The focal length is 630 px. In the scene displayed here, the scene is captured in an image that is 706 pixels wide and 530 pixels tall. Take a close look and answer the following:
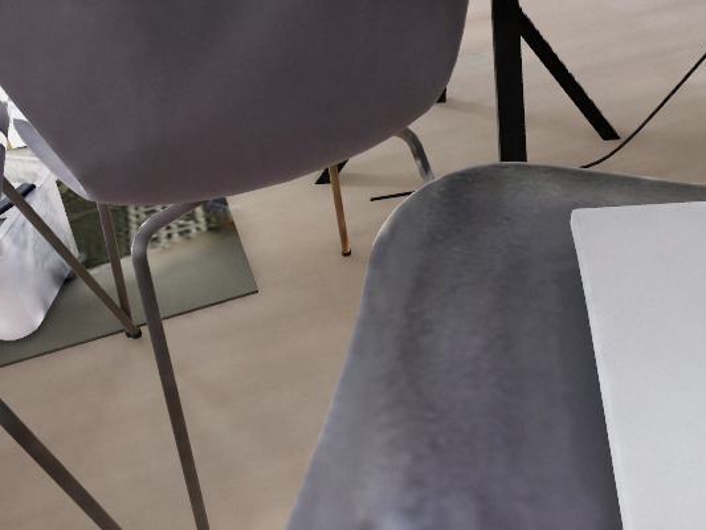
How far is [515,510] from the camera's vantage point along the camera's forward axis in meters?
0.300

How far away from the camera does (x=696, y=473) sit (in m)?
0.280

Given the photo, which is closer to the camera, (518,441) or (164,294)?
(518,441)

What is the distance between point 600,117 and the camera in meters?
1.462

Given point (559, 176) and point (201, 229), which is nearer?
point (559, 176)

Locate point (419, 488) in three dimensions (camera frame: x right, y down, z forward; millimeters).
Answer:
(33, 112, 316)

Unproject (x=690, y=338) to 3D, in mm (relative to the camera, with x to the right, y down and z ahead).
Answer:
(187, 41, 343)

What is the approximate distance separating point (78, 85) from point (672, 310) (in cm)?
42.2

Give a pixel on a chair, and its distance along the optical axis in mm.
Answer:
[215, 66], 472 mm

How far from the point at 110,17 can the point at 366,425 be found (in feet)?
1.034

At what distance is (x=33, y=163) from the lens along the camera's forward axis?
125.1 cm

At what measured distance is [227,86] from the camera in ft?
1.597

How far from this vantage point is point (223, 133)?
1.693 feet

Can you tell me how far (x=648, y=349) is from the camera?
1.118ft

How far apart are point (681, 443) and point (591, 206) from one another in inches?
9.79

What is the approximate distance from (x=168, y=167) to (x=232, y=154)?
0.053 metres

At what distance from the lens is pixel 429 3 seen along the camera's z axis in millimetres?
540

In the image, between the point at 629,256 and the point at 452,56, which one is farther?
the point at 452,56
